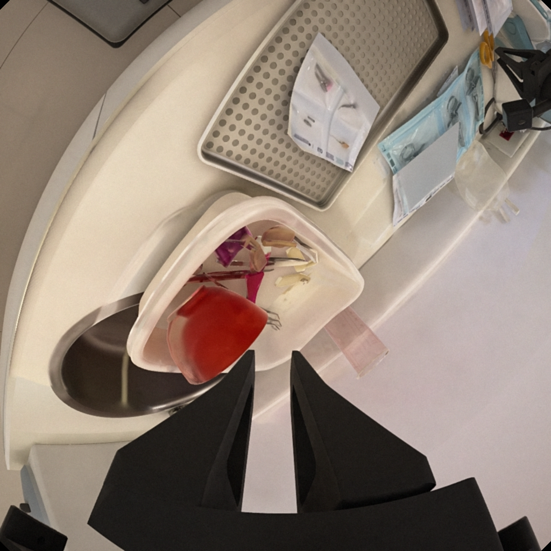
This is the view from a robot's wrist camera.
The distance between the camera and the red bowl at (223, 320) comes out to 232 mm.
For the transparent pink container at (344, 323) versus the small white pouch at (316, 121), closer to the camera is the small white pouch.
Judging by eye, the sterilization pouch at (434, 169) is 359 mm from the camera.
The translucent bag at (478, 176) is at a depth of 392 mm.
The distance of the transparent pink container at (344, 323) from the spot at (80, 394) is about 472 mm.
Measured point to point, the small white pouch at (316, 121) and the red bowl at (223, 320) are 196 mm apart.
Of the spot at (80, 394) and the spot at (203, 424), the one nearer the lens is the spot at (203, 424).
